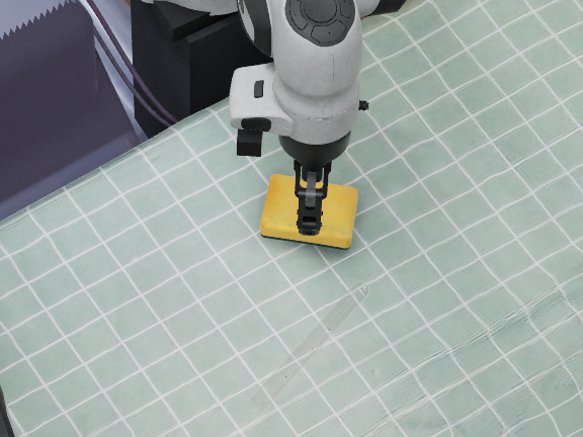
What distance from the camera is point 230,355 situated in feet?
10.86

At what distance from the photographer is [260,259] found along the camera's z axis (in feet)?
11.07

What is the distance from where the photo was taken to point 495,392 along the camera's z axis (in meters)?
3.29

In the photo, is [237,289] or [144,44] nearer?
[237,289]

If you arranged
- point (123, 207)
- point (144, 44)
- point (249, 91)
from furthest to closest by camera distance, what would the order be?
point (144, 44)
point (123, 207)
point (249, 91)

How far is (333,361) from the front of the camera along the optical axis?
3308mm

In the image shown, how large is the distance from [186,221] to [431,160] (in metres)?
0.28

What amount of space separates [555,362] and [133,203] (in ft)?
1.60

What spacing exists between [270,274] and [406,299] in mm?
148

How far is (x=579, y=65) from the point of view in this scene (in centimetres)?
351.9

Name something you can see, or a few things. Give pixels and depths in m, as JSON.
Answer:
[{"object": "clear tube", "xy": [354, 292], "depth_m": 3.332}]

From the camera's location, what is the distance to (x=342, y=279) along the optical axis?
11.040 ft

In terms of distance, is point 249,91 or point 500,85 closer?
point 249,91

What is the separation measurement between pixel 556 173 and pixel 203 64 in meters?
0.43

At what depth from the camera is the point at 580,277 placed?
11.048ft

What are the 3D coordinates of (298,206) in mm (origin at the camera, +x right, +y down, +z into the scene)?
(7, -13, 3376)

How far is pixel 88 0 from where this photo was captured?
143.10 inches

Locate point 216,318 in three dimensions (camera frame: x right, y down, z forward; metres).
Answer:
(-0.080, 0.106, 3.335)
